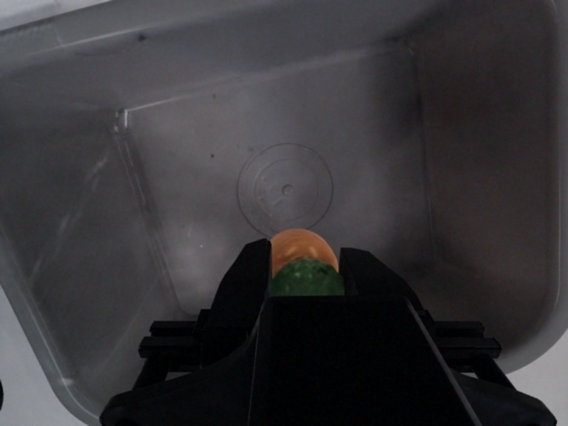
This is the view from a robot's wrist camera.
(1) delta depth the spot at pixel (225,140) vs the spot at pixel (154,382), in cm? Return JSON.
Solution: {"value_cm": 10.1}
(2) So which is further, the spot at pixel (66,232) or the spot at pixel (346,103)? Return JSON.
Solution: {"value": "spot at pixel (346,103)"}
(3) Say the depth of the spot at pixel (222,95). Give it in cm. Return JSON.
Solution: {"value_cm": 16.8}
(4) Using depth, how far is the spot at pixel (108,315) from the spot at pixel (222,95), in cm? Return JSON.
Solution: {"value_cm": 13.8}
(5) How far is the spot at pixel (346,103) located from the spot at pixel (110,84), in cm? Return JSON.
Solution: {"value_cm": 12.4}
